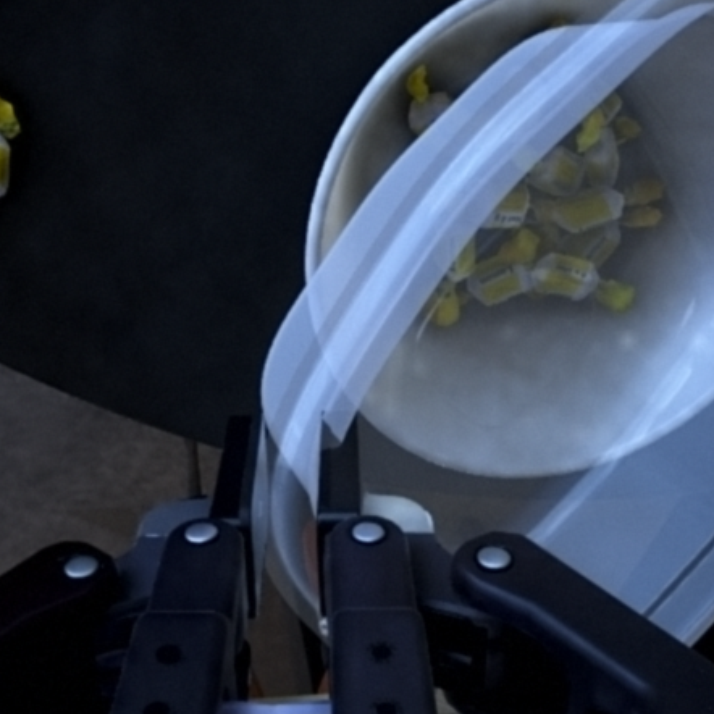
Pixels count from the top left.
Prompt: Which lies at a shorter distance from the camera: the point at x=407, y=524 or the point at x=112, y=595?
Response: the point at x=112, y=595

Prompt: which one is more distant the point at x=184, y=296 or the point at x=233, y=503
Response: the point at x=184, y=296

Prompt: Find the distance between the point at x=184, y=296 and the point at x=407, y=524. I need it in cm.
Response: 21.4 cm

